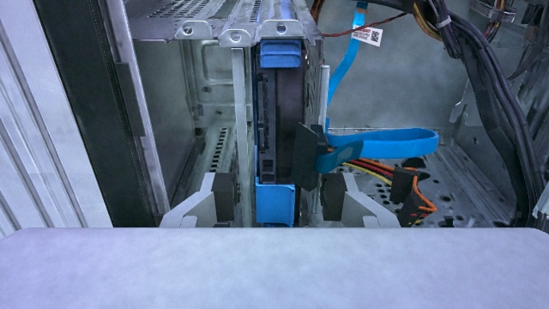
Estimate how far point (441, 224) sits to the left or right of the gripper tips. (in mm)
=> right by 112mm
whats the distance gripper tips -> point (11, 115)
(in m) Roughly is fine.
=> roughly 0.30m
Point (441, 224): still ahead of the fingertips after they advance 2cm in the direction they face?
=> yes
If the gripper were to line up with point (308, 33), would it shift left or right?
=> right
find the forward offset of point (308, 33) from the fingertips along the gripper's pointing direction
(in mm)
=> roughly 23mm
